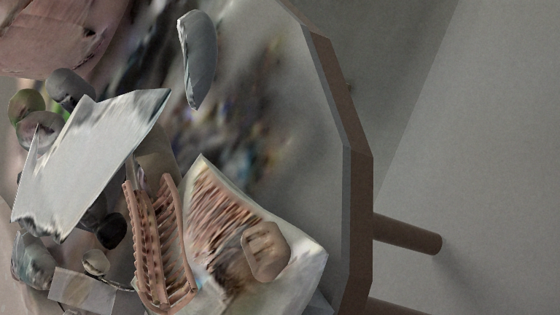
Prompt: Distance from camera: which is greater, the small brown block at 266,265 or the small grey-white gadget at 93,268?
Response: small grey-white gadget

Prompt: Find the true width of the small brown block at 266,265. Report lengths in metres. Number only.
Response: 0.04

